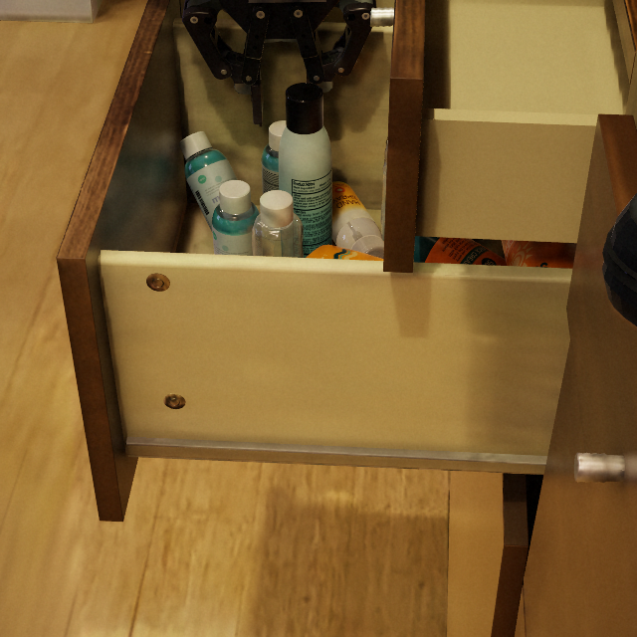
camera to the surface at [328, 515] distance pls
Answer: 1847 millimeters
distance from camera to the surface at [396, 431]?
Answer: 845 millimeters
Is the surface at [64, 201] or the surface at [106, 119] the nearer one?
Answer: The surface at [106, 119]
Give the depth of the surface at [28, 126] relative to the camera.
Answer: 2609 millimeters
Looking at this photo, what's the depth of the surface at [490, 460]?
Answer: 849 millimeters
